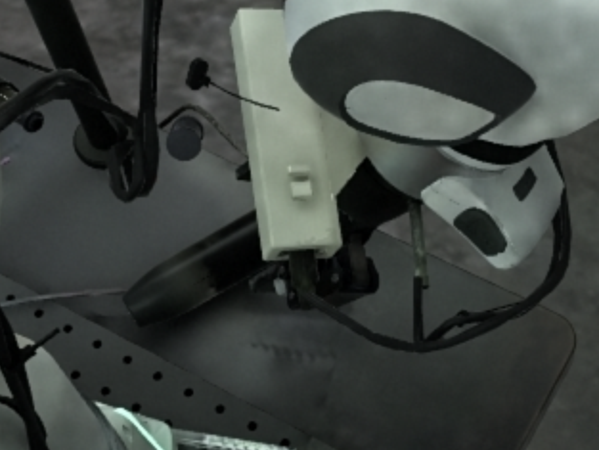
Query: Using depth, how far is the black cylinder at <146, 297> from the spot at <381, 209>?
[A] 35.1 centimetres [B] 24.5 centimetres
Result: [B]
Query: More than 80 centimetres between the camera and the spot at <576, 167>?
[A] No [B] Yes
Result: [B]
Query: Please report the distance between the lens and the black cylinder at <146, 297>.
[A] 91.9 centimetres [B] 164.7 centimetres
Result: [A]
